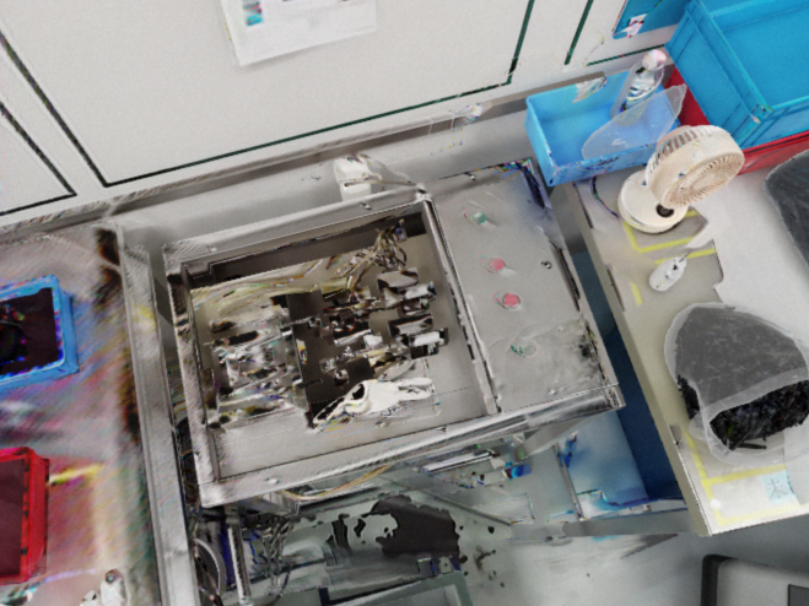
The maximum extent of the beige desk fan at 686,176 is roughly two hundred twenty-one millimetres.
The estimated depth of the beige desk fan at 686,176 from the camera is nine hundred seventy-two millimetres.
